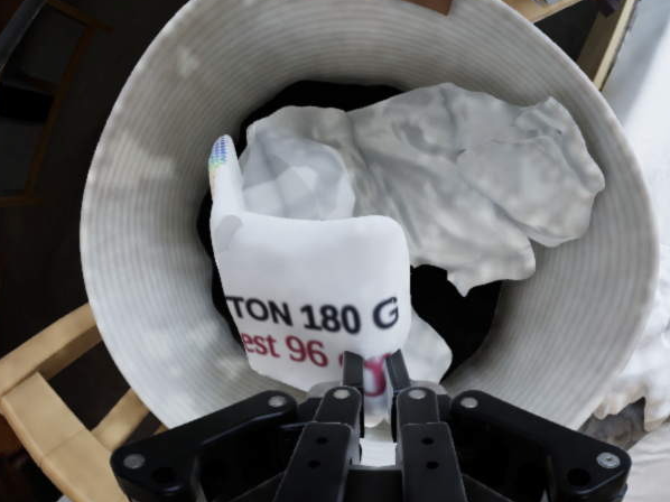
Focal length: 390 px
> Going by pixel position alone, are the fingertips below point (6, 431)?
no
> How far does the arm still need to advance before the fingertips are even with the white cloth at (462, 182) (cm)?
17.0
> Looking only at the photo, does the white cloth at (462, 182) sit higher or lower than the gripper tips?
higher
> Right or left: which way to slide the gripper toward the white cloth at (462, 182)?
right
